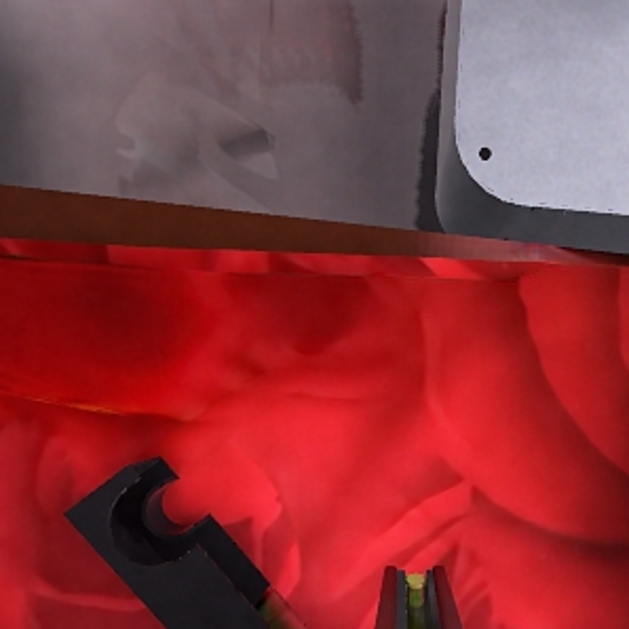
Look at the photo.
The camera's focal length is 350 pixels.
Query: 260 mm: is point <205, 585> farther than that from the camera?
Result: no
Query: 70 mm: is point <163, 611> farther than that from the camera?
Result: yes
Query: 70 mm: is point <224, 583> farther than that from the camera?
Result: yes
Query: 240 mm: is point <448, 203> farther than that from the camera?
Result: yes
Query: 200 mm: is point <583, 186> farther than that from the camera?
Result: yes
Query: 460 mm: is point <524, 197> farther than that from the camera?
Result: no
